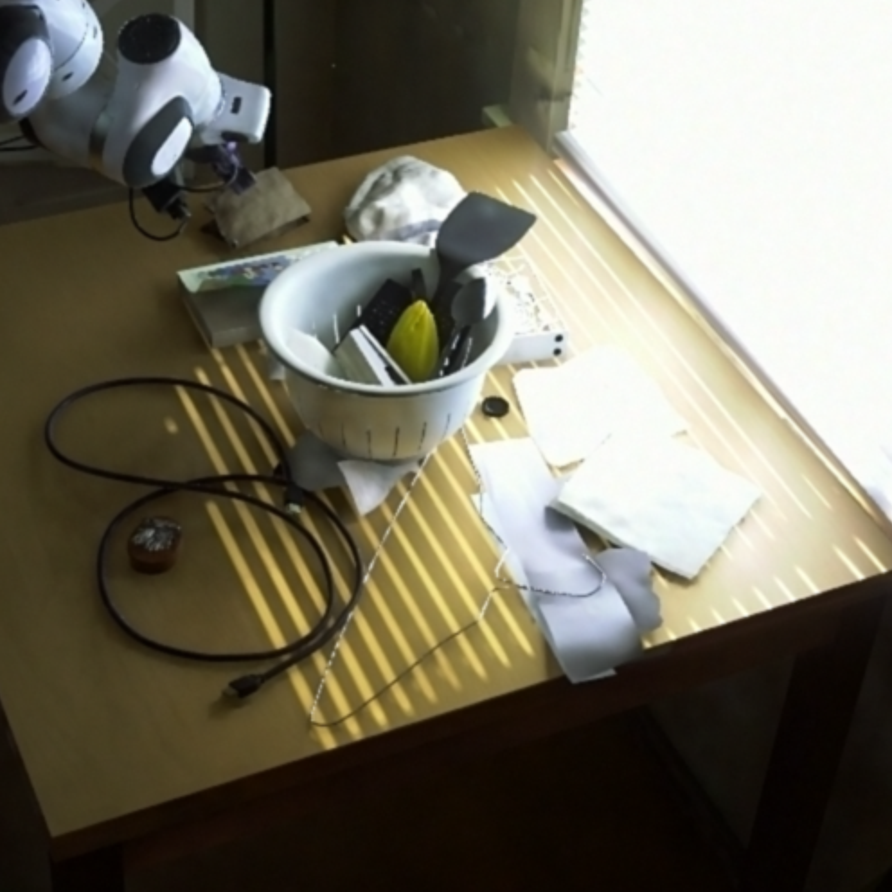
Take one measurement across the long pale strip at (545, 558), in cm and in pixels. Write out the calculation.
Real span ≈ 8.3 cm
Edges: (512, 577), (580, 539)
Apparent span = sqrt((580 - 512)^2 + (577 - 539)^2) = 78 px
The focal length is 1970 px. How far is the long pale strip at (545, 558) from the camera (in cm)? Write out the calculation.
Depth = focal length * real span / apparent span = 1970 * 8.3 / 78 = 209.6 cm
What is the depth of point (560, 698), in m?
1.899
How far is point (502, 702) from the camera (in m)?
1.862
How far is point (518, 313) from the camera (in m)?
2.257
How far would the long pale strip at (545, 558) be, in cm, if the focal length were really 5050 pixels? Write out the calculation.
Depth = focal length * real span / apparent span = 5050 * 8.3 / 78 = 537.4 cm
